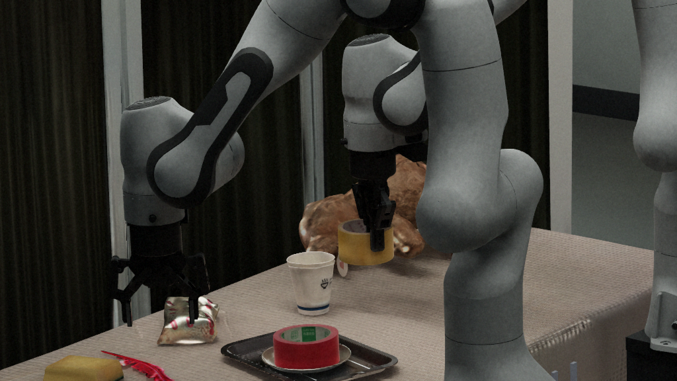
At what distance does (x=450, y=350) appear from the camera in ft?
12.006

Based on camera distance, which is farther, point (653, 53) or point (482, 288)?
point (653, 53)

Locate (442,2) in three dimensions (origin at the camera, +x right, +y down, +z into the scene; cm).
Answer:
(14.0, -25.3, 353.3)

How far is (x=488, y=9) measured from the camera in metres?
3.559

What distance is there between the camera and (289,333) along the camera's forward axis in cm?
405.3

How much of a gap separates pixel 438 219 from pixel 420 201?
44mm

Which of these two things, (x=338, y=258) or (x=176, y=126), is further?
(x=338, y=258)

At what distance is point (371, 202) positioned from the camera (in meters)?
4.190

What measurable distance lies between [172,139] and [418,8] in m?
0.404

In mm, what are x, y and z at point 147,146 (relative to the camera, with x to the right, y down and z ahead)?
(-272, -63, 3745)

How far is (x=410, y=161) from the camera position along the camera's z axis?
450.5cm

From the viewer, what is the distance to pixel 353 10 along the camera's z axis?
11.533 feet

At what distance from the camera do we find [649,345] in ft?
13.189

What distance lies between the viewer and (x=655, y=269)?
4030 millimetres

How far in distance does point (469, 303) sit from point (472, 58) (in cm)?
34.3

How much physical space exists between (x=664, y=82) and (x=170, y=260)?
30.77 inches

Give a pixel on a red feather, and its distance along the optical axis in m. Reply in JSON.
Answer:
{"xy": [144, 366], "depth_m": 4.045}

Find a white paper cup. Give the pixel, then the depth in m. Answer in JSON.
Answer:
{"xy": [320, 280], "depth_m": 4.249}

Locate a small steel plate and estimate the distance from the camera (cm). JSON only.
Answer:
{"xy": [343, 354], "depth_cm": 405.1}

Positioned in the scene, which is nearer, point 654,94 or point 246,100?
point 246,100
